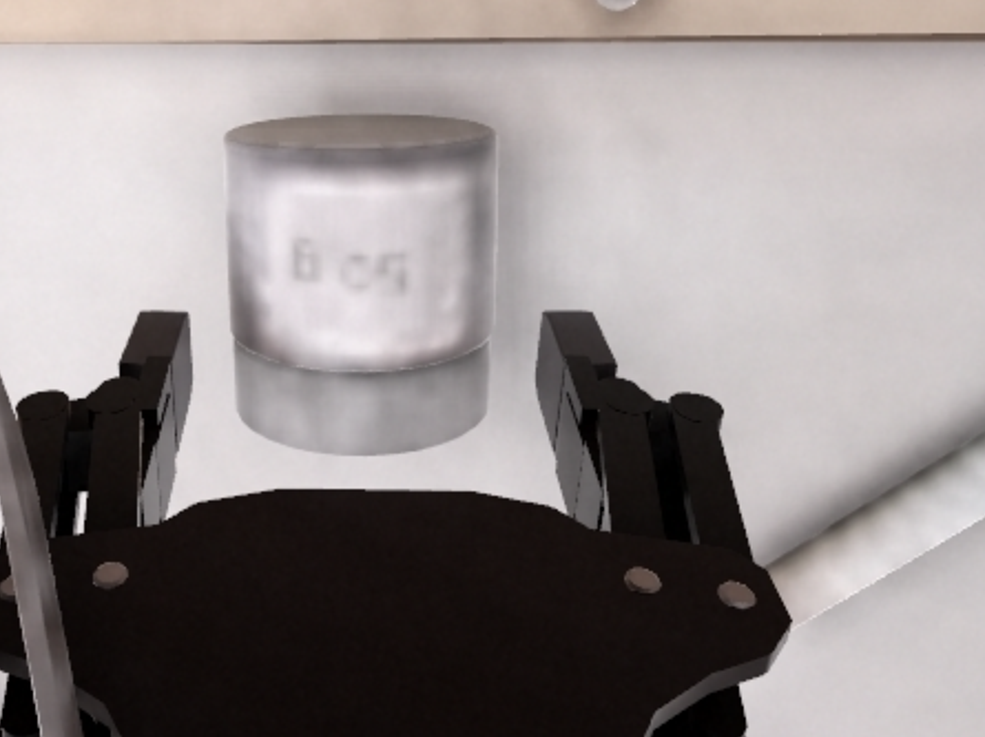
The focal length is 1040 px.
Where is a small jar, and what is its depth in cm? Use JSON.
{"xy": [381, 202], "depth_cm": 17.0}
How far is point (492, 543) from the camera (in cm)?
12.3
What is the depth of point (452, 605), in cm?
11.4
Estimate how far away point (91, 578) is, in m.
0.12
